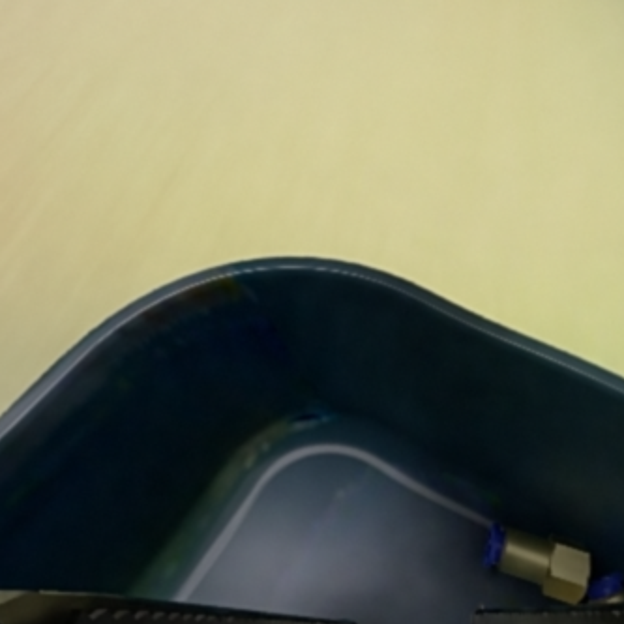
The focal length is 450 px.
(1) Depth check: which is nearer the camera, the pipe connector at (572, 568) or the point at (124, 117)?
Solution: The pipe connector at (572, 568).
(2) What's the range from the camera to the point at (261, 585) in meters? Roughly is fine.
Solution: Approximately 0.12 meters.
(3) Which one is farther, camera-wise: the point at (14, 167) or the point at (98, 435)?
Solution: The point at (14, 167).
(4) what depth is the point at (491, 508) at
Use meters. Roughly is fine.
Solution: Approximately 0.12 meters.
(5) Work out how far the point at (184, 486) is from the pipe connector at (572, 568). Use meters. Roughly is fine.
Solution: Approximately 0.11 meters.
(6) Can you tell how far the point at (184, 486) is from the camera in meters? Roughly is fine.
Solution: Approximately 0.13 meters.
